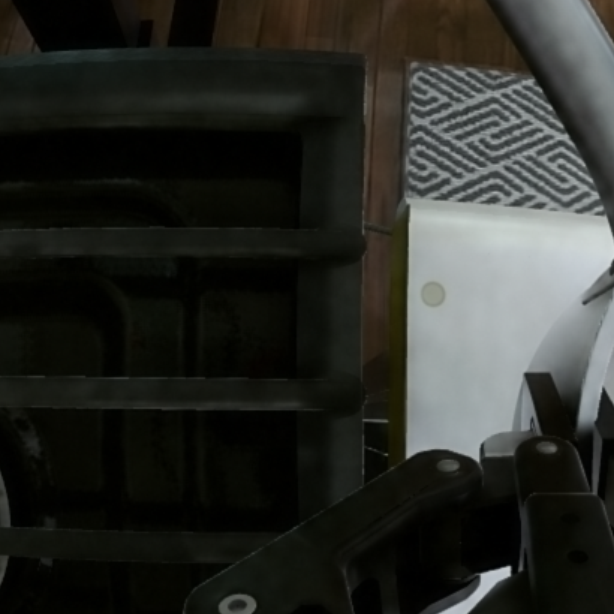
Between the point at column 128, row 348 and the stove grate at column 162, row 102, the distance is 3.7 inches.
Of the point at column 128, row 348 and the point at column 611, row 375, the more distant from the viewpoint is the point at column 128, row 348.
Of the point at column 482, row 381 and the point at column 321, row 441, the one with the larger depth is the point at column 482, row 381.
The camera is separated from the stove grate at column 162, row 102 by 9.3 inches.
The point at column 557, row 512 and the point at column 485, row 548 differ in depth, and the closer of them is the point at column 557, row 512.
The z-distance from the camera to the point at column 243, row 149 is 10.7 inches.
